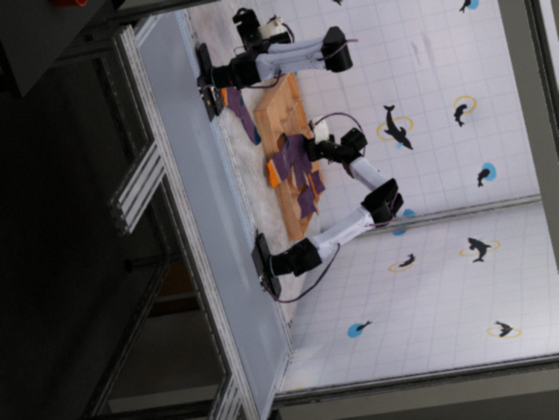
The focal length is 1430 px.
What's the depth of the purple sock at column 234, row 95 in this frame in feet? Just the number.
13.9

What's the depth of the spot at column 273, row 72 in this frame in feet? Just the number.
13.0

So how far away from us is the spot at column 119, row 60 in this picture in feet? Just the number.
11.4

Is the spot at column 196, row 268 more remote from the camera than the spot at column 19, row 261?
Nope

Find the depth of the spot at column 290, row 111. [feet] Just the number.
15.5

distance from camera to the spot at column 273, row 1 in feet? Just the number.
15.5

